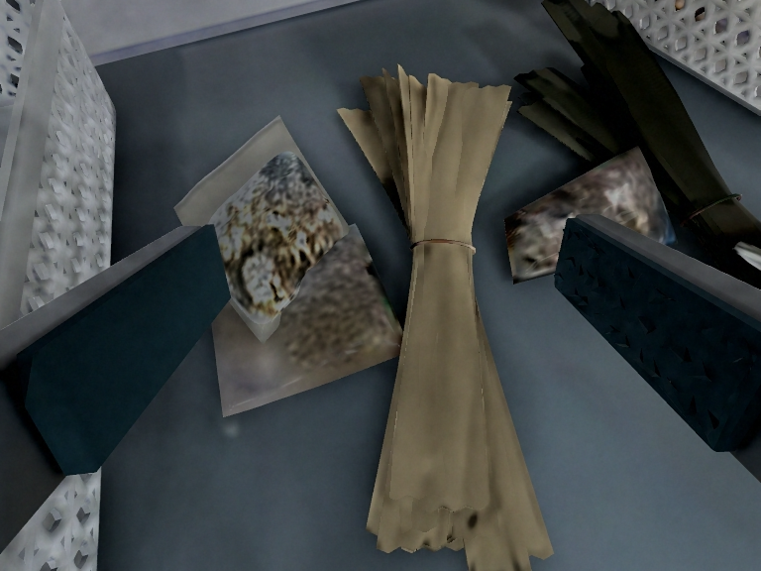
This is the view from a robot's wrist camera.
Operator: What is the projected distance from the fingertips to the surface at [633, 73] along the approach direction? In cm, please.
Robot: ~12.9 centimeters
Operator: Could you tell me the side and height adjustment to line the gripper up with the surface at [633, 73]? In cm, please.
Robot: 12.6 centimeters to the right / 4.9 centimeters up
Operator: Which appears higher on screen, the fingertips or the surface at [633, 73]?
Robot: the surface at [633, 73]
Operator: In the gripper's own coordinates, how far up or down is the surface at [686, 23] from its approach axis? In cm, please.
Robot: 7.6 centimeters up
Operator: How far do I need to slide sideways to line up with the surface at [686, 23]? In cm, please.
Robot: 16.8 centimeters to the right
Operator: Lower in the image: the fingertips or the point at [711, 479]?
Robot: the point at [711, 479]
